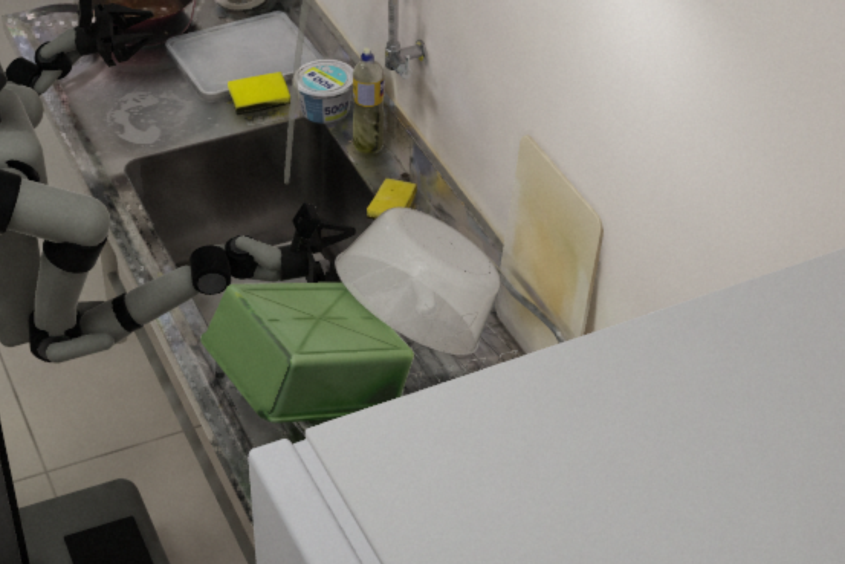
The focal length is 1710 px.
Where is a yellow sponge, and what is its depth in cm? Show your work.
Pixel: (248, 101)
Edge pixels: (231, 98), (286, 87)
Span in pixels = sqrt((286 - 231)^2 + (98 - 87)^2) = 56 px
True span ≈ 11.6 cm
Distance from the camera = focal length * true span / span in pixels = 1710 * 11.6 / 56 = 354.2 cm
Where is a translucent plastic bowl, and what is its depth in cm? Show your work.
Pixel: (408, 262)
Edge pixels: (359, 235), (487, 321)
Span in pixels = sqrt((487 - 359)^2 + (321 - 235)^2) = 154 px
True span ≈ 24.5 cm
Distance from the camera = focal length * true span / span in pixels = 1710 * 24.5 / 154 = 272.0 cm
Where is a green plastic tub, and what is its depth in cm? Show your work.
Pixel: (254, 340)
Edge pixels: (209, 353), (413, 353)
Span in pixels = 413 - 209 = 204 px
True span ≈ 31.2 cm
Distance from the camera = focal length * true span / span in pixels = 1710 * 31.2 / 204 = 261.5 cm
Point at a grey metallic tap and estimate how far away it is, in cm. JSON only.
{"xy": [393, 61], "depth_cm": 299.3}
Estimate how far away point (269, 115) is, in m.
3.392
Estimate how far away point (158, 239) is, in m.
3.102
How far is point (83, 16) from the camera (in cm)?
307.0
